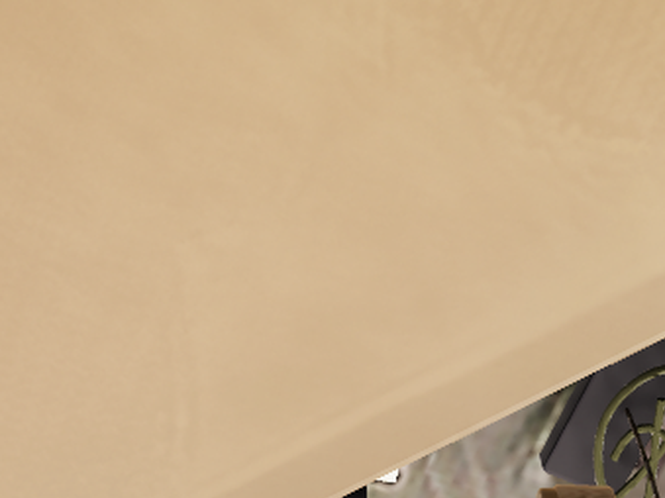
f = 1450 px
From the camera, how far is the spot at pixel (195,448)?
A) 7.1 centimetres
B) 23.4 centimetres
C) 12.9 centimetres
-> B)
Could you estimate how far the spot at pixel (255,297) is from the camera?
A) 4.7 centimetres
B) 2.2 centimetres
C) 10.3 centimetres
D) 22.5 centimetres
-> D)
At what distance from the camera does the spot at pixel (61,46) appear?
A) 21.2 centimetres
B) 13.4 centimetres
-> A)
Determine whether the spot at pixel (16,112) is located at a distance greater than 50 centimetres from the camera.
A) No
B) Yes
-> A)
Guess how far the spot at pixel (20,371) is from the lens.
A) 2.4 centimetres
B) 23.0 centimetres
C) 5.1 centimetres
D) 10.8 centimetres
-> B)
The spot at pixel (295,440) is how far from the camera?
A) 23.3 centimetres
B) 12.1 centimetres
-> A)
